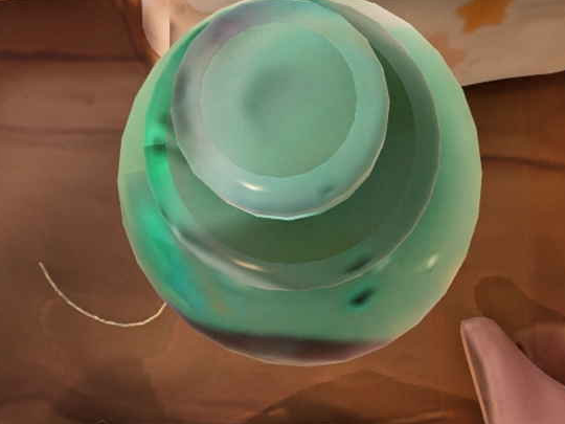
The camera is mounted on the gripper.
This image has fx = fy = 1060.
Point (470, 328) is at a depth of 261 mm.
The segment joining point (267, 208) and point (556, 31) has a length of 176 mm.
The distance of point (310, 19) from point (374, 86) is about 8 mm.
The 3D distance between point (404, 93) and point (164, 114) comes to 26 mm.
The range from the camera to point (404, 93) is 116 mm.
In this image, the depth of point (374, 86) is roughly 93 mm.
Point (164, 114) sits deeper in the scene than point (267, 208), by 24 mm.
